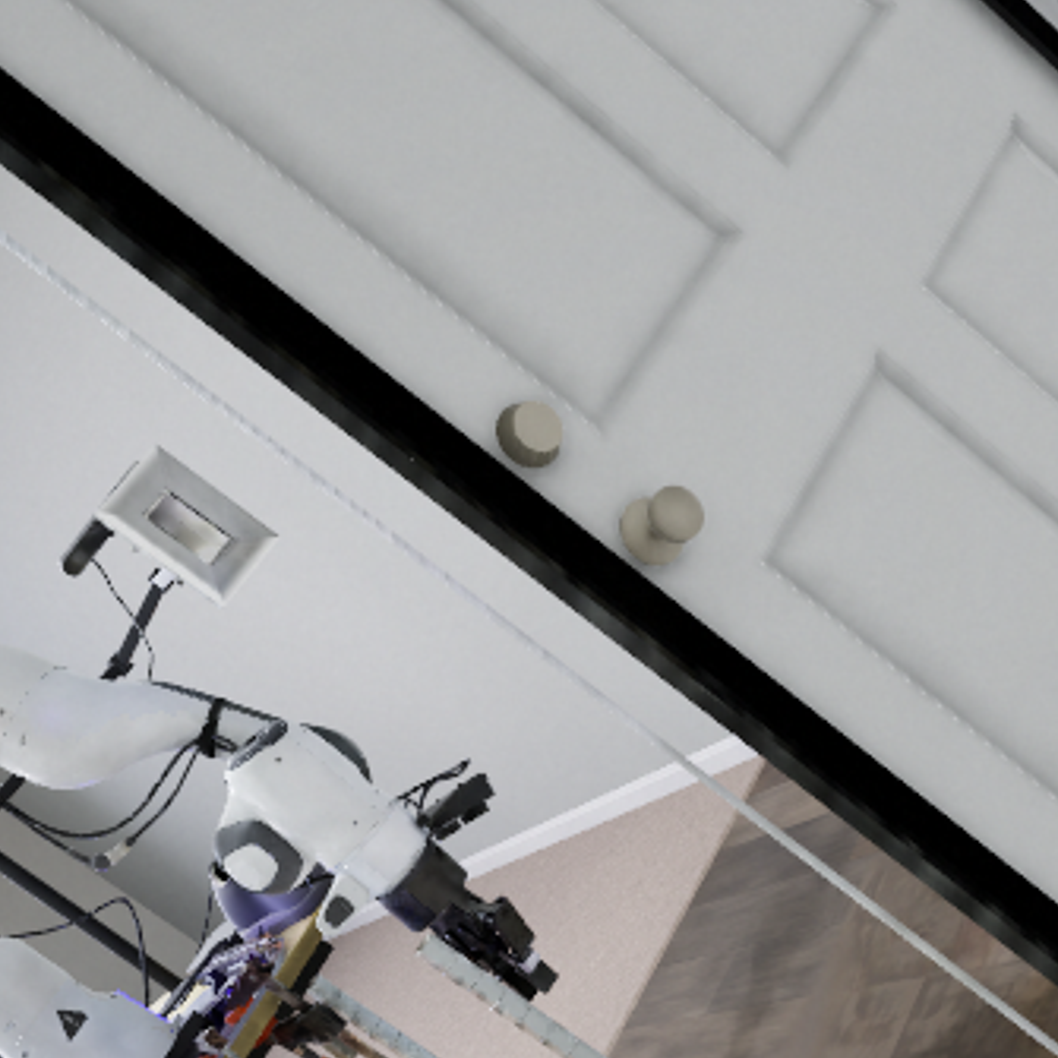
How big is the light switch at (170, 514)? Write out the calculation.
Actual size ~ 12.2 cm
Opposite edges: (125, 480), (248, 572)
Apparent size = sqrt((248 - 125)**2 + (572 - 480)**2) = 154 px
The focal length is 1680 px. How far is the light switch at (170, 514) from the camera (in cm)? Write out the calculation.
Distance = focal length * actual size / apparent size = 1680 * 12.2 / 154 = 133.1 cm
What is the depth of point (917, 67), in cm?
187.2
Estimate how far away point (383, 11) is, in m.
1.556
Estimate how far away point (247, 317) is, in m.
1.385
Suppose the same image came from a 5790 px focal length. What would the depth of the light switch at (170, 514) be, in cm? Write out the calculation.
Distance = focal length * actual size / apparent size = 5790 * 12.2 / 154 = 458.7 cm
